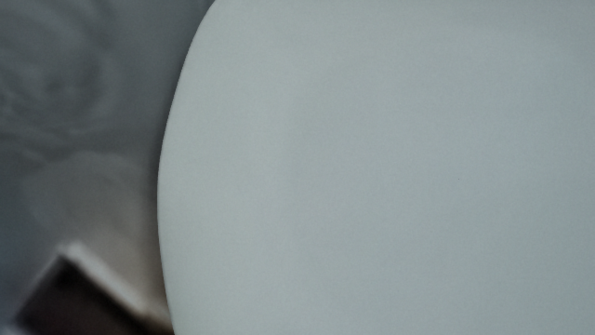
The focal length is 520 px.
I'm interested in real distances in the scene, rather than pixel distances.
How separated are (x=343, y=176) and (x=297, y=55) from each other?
47 millimetres

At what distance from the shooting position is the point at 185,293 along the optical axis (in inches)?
5.83

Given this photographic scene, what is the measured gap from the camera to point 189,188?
16.1 centimetres

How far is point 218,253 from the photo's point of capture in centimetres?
15.6

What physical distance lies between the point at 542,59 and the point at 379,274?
0.093 m

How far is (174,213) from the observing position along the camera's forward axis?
0.156 m

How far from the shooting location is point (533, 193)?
164mm

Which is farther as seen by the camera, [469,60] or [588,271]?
[469,60]

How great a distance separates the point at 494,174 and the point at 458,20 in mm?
58

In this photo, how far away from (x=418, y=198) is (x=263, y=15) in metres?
0.082

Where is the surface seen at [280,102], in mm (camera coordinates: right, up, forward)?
(-6, 22, 179)

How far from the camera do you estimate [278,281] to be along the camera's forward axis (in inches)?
6.22

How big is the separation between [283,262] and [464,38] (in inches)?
3.96

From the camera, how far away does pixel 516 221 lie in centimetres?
16.1

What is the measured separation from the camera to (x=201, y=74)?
0.173m

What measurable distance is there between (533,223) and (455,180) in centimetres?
2.6

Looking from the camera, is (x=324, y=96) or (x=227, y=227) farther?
(x=324, y=96)

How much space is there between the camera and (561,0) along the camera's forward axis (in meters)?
0.181

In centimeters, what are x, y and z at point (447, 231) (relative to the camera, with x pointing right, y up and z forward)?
(4.6, -2.0, 16.2)

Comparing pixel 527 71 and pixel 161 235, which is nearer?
pixel 161 235

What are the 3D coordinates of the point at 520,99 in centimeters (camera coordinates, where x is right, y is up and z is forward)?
(7.4, 2.3, 17.5)
